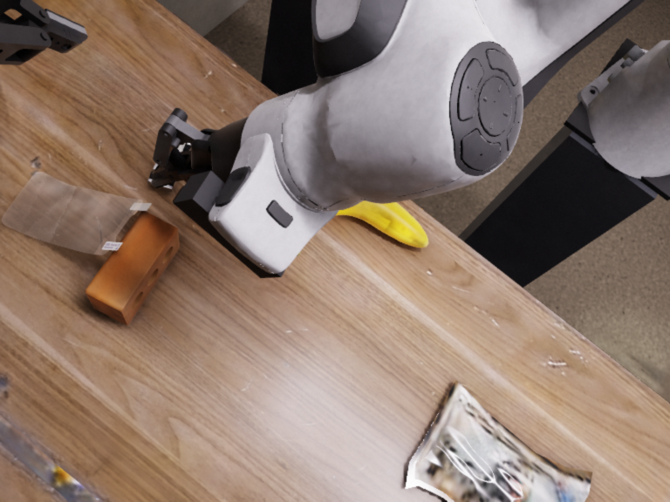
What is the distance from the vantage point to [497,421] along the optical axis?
2.127 ft

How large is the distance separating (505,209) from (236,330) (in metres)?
0.564

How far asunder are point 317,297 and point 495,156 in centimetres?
36.2

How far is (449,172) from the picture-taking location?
1.101 ft

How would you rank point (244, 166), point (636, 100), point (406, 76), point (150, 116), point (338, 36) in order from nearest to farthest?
point (406, 76)
point (338, 36)
point (244, 166)
point (150, 116)
point (636, 100)

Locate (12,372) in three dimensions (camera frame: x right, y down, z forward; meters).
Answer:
(-0.306, 0.116, 0.584)

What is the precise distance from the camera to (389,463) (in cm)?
62.0

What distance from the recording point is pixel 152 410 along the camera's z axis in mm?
595

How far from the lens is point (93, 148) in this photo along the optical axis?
2.249ft

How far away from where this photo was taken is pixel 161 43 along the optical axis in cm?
75.5

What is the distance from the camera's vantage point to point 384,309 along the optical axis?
0.681 meters

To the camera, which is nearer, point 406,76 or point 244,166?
point 406,76

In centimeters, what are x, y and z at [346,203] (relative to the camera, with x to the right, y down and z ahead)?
(0.8, -3.2, 41.3)

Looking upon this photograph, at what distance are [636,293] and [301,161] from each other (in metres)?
1.673

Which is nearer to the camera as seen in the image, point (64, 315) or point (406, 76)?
point (406, 76)

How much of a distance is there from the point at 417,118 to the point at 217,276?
38.7 centimetres

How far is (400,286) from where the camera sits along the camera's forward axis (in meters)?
0.695
